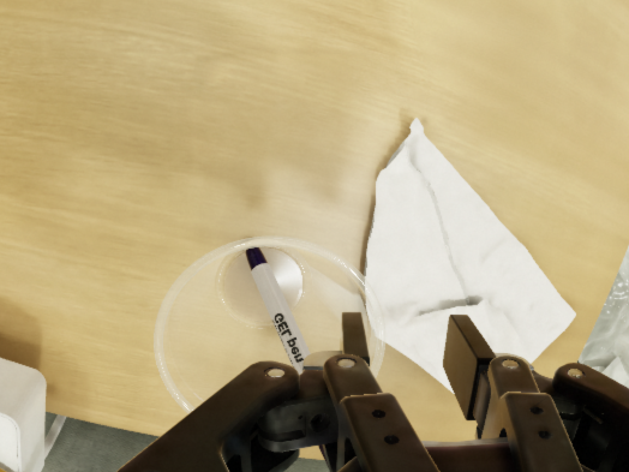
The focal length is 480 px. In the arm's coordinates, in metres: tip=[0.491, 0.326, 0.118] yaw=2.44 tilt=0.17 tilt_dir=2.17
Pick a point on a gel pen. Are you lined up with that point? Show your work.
Gel pen: pixel (292, 336)
Going straight down, the gripper lands at: (345, 248)
Error right in the picture ≈ -0.034 m
Error up in the picture ≈ -0.026 m
Picture right, in the arm's axes = (cos(yaw), sin(yaw)) = (cos(2.44), sin(2.44)) = (-0.764, 0.645)
Picture up, in the arm's axes = (-sin(yaw), cos(yaw)) = (-0.645, -0.764)
Move = error right × picture right + error up × picture up = -0.034 × (-0.764, 0.645) + (-0.026) × (-0.645, -0.764) = (0.043, -0.002) m
New position = tip + move = (0.491, 0.326) + (0.043, -0.002) = (0.534, 0.324) m
Distance to move = √(0.043² + (-0.002)²) = 0.043 m
Lined up (within 0.02 m)? 0.043 ≥ 0.02, so no
